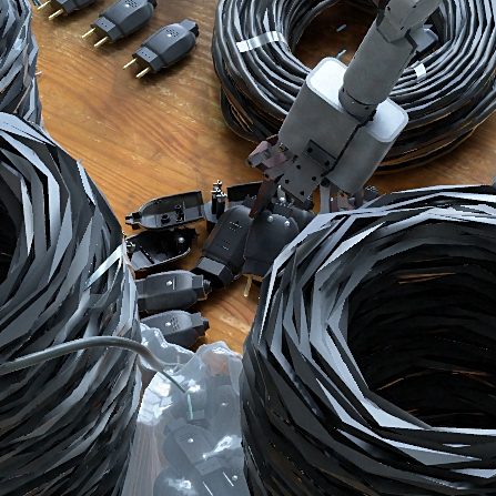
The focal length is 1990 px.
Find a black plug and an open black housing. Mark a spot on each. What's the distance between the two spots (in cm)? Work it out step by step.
Black plug: at (174, 49), depth ≈ 201.7 cm
Open black housing: at (191, 203), depth ≈ 188.6 cm
Gap across the image ≈ 15.8 cm
Depth gap = 201.7 - 188.6 = 13.1 cm
Total distance = sqrt(gap across the image^2 + depth gap^2) = sqrt(15.8^2 + 13.1^2) = 20.5 cm
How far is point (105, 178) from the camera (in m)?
1.932
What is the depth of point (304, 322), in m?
1.357
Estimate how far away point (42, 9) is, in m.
2.085
